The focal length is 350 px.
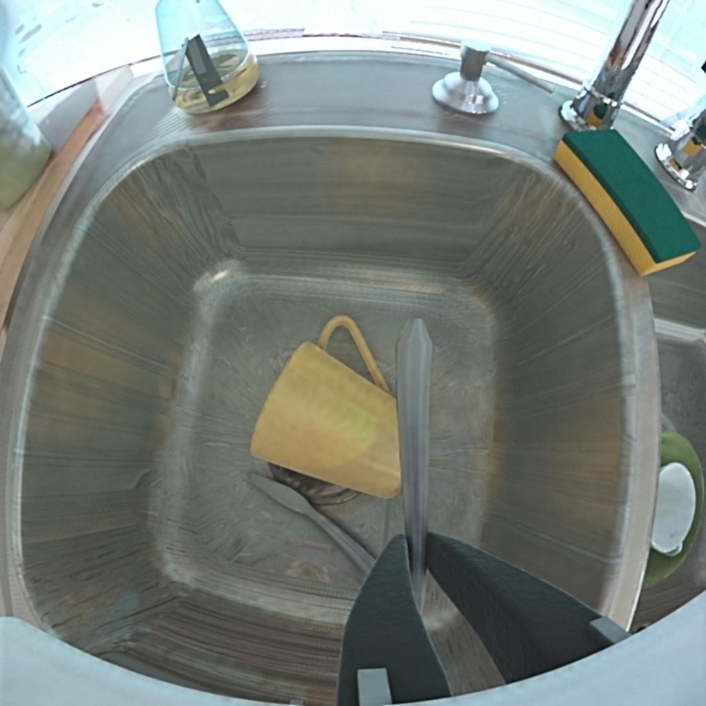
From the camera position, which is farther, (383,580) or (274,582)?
(274,582)

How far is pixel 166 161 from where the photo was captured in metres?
0.22

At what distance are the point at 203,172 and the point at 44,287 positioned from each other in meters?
0.15

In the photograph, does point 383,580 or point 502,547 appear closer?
point 383,580

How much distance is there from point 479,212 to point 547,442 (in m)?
0.18

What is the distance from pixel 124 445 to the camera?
26.6 cm

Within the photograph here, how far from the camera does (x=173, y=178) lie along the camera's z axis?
0.23 meters

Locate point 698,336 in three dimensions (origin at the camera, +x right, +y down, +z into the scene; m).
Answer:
(0.485, -0.024, 0.319)

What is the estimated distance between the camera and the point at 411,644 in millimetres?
53

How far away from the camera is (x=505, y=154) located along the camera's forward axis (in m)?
0.19

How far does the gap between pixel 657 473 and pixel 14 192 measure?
56.2 centimetres

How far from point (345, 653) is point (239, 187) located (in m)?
0.29

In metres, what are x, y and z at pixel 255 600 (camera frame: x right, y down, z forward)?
(-0.096, 0.243, 0.275)

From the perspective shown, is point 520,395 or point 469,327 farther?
point 469,327

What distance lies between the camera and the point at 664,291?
276mm

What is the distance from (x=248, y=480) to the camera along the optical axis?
0.32m

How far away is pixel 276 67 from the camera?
0.22 m
